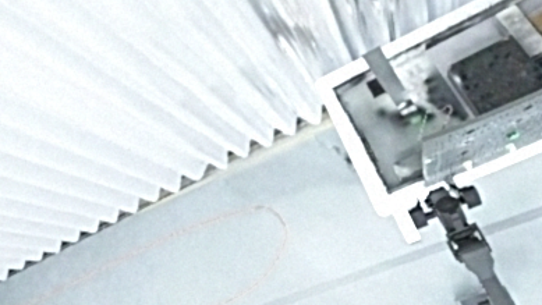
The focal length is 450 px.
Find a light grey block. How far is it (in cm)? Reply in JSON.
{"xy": [516, 18], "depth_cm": 155.8}
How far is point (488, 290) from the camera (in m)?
1.023
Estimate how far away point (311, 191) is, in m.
2.586
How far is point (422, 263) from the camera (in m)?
2.237
